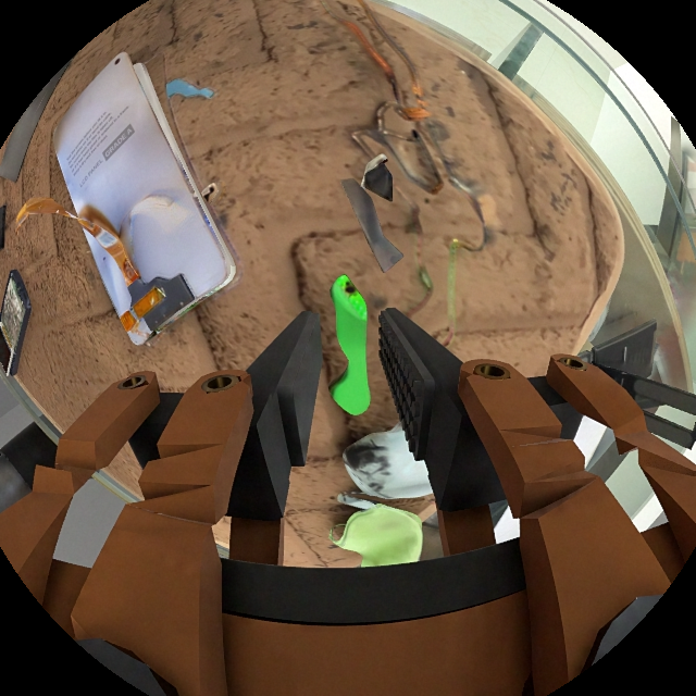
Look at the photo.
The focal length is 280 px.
Please tell me whether the light green cloth at (x=401, y=538) or the white phone display at (x=113, y=187) is farther from the camera. the light green cloth
More than 8 cm between the camera and the bright green plastic strip at (x=345, y=300)? Write 1 for yes and 0 for no. 1
How far from the camera would you say the small dark grey scrap at (x=383, y=176) is? No need to be exact. 10 cm
Depth comparison between the small grey blade at (x=390, y=258) and point (x=350, y=622): which is farther? the small grey blade at (x=390, y=258)
How far is point (x=483, y=334) from me, looking through this camera? No need to be exact. 13 cm
Say how far the small dark grey scrap at (x=383, y=176) is from the bright green plastic strip at (x=345, y=300). No need to be exact. 6 cm
Please report the distance between the lens and point (x=348, y=160). No need to be exact. 10 cm
